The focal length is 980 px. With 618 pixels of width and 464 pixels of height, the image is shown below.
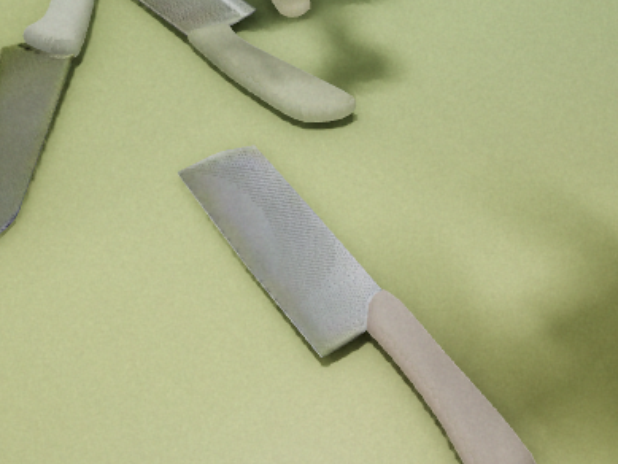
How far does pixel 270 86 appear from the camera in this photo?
601mm

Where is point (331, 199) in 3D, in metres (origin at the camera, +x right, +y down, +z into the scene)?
(0.013, -0.019, 0.560)

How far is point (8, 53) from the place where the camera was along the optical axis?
2.089 feet

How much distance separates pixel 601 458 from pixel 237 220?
0.228 m

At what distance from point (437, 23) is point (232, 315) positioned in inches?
10.84

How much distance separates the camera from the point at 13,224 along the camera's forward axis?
55.3 centimetres

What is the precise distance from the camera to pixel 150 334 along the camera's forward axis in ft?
1.643

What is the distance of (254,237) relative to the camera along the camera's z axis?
53.5cm

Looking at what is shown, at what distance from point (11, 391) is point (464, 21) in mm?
383

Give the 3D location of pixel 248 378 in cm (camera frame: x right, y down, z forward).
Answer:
(-3.0, 7.2, 48.2)

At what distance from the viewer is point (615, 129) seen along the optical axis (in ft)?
1.944

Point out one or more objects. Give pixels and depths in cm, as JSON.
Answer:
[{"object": "white handled chef knife", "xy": [61, 37], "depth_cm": 62.9}]

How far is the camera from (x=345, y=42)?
654 millimetres

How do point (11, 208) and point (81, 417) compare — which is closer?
point (81, 417)

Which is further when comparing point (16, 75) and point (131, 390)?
point (16, 75)

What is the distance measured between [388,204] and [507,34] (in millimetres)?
178

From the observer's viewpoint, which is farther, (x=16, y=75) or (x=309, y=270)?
(x=16, y=75)

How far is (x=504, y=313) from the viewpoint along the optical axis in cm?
50.4
